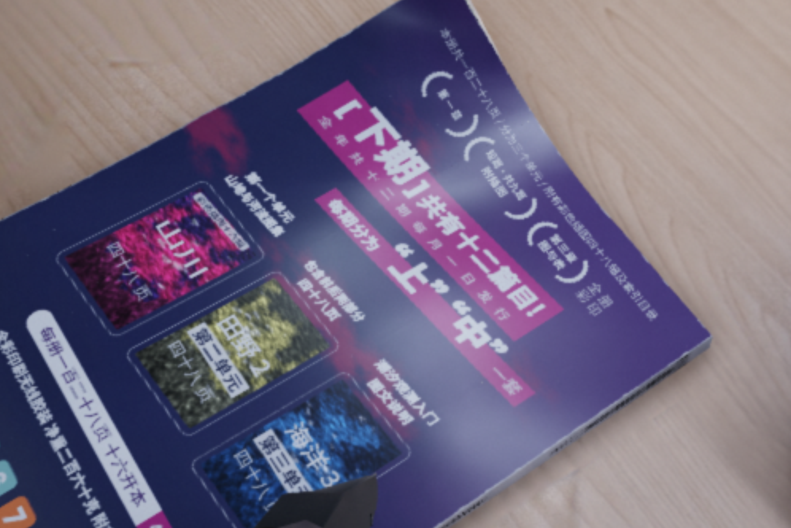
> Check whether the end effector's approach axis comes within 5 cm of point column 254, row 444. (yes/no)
no
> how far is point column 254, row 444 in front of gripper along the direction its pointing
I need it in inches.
around 3.8 in
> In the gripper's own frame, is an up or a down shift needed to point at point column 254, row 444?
down
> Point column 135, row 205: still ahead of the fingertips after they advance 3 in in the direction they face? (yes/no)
yes
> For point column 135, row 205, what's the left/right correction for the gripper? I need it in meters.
left by 0.169 m
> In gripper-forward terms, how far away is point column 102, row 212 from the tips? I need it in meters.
around 0.135 m
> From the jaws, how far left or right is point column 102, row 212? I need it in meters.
left by 0.180 m
